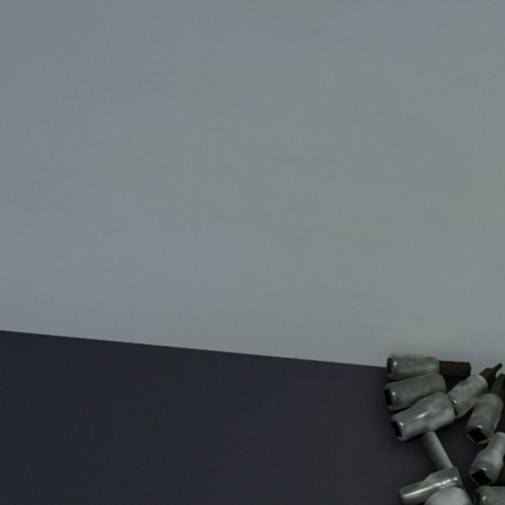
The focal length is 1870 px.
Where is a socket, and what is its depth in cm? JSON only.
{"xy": [429, 416], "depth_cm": 73.9}
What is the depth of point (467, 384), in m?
0.754
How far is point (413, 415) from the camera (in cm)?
73.8
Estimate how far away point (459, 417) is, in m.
0.751
